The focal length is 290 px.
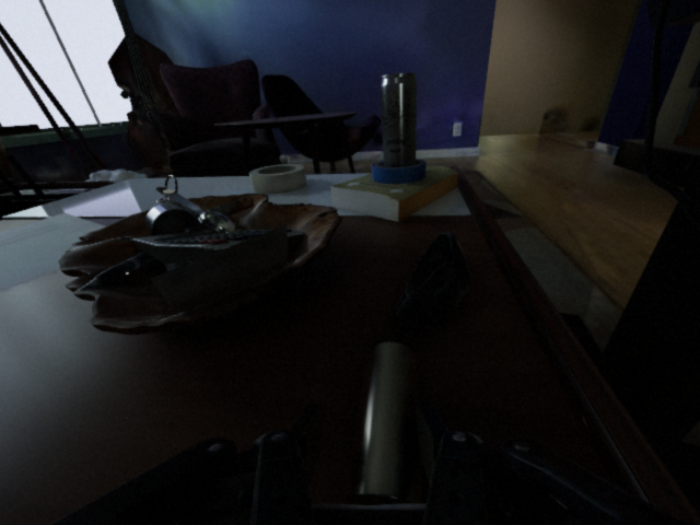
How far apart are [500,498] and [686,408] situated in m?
0.360

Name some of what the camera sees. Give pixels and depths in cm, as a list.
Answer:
- sunglasses (417,304): 21.3 cm
- silver can (397,130): 45.1 cm
- pen (116,270): 26.7 cm
- olive-green book (345,193): 46.8 cm
- metal cylinder (382,423): 13.0 cm

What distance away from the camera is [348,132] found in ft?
5.825

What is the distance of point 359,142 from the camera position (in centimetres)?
191.6

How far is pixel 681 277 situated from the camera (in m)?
0.244

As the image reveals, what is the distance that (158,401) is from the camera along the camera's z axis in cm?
19.4

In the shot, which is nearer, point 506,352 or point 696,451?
point 506,352

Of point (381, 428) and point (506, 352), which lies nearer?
point (381, 428)

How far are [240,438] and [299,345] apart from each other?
71 mm

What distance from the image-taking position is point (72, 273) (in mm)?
275

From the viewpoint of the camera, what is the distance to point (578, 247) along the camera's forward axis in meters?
1.101

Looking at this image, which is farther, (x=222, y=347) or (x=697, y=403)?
(x=697, y=403)

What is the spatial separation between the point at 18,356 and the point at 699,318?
0.566 meters

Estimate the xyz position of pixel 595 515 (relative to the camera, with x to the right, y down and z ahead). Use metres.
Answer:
(0.056, 0.057, 0.061)

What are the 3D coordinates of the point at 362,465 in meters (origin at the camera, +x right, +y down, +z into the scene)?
(0.006, 0.084, 0.119)

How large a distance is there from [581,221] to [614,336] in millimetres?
1285

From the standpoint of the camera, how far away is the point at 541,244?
1.126 metres

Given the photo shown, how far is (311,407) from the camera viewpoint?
13.3cm
